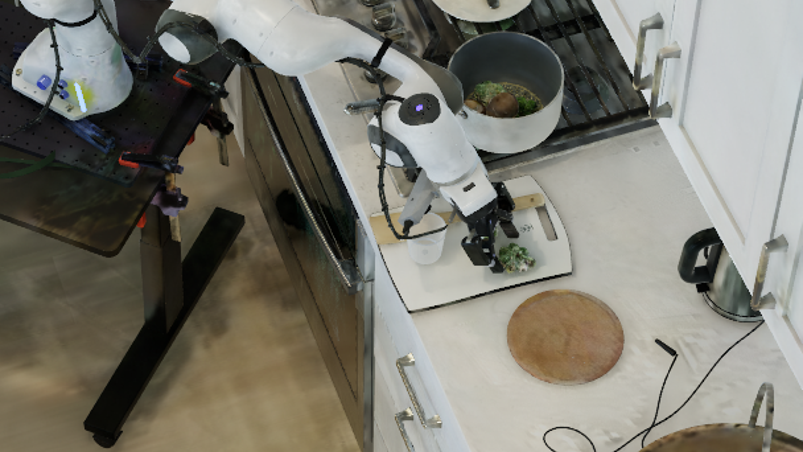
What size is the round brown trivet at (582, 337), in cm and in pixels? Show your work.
Physical size ≈ 19.2 cm
Endpoints: (507, 337), (624, 337)
Size in pixels = 624 - 507 = 117 px
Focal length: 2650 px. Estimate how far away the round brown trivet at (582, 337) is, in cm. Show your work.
Distance = focal length × physical size / size in pixels = 2650 × 19.2 / 117 = 434.9 cm
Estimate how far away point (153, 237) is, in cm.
513.7
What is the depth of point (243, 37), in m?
4.32
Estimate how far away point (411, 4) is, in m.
4.78
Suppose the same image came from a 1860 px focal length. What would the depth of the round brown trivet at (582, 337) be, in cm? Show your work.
Distance = focal length × physical size / size in pixels = 1860 × 19.2 / 117 = 305.2 cm
